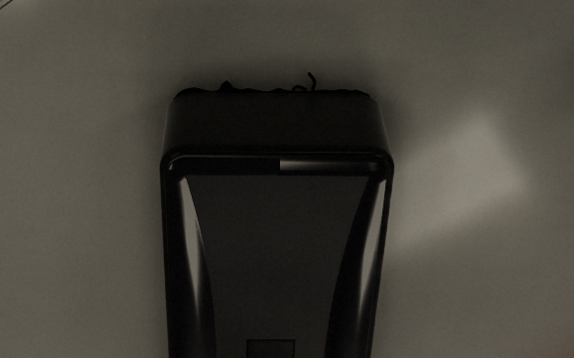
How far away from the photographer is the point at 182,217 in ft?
0.595

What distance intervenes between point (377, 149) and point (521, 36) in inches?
1.76

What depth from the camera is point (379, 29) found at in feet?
0.624

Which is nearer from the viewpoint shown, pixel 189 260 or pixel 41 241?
pixel 189 260

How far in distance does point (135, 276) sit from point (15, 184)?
0.039 m

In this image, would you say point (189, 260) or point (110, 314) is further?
point (110, 314)

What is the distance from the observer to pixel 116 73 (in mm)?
194

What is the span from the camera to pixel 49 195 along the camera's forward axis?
211 millimetres

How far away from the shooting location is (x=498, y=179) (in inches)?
8.38

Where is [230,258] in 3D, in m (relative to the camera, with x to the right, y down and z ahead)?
(-0.012, 0.017, 0.188)

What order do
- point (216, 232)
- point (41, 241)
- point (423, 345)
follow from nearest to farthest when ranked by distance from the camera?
1. point (216, 232)
2. point (41, 241)
3. point (423, 345)

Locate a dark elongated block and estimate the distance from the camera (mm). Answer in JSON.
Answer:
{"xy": [292, 177], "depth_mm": 177}

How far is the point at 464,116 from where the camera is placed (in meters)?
0.203

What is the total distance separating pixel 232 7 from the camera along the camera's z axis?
7.34 inches

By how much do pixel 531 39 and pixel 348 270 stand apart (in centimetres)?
6.4

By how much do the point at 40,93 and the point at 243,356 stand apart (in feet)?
0.251

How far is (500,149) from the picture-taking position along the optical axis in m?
0.208

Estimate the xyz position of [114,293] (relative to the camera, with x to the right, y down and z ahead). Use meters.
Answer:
(-0.045, 0.030, 0.229)
